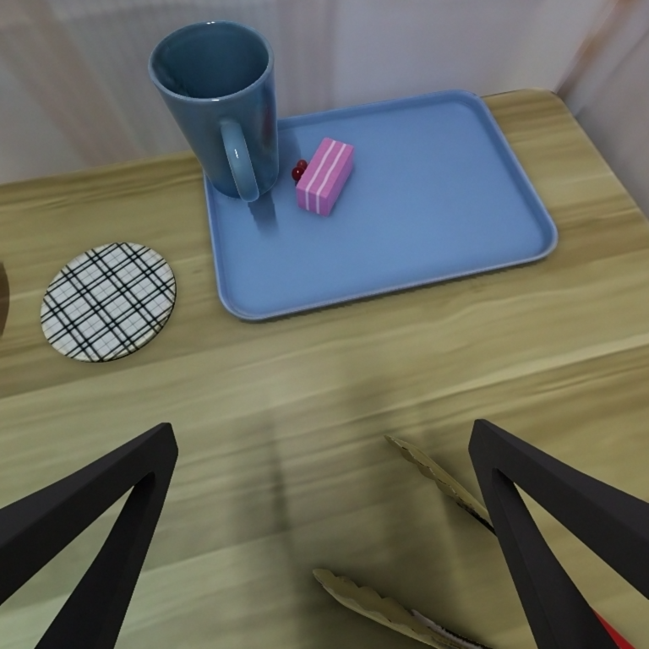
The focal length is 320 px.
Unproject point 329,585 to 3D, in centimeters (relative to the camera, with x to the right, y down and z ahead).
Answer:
(0.3, 15.7, 19.4)

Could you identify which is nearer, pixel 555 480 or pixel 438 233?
pixel 555 480

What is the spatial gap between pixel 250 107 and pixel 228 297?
138 millimetres

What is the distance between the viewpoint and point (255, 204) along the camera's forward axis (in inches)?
11.97

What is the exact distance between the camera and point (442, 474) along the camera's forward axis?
0.204 metres

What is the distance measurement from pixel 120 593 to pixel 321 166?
0.968 ft

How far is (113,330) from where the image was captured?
259 mm

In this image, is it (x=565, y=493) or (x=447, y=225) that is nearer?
(x=565, y=493)

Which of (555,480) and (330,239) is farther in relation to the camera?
(330,239)

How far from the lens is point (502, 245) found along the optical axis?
288 millimetres

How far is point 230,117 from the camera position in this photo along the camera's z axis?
0.221m

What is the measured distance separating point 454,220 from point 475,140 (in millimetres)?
106

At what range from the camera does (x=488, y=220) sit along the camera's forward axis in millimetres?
298

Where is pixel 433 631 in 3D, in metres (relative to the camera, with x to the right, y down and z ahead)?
(0.064, 0.182, 0.191)

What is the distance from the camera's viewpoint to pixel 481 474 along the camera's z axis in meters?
0.102

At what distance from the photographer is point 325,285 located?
27.4cm

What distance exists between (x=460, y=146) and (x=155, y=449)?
1.222 feet
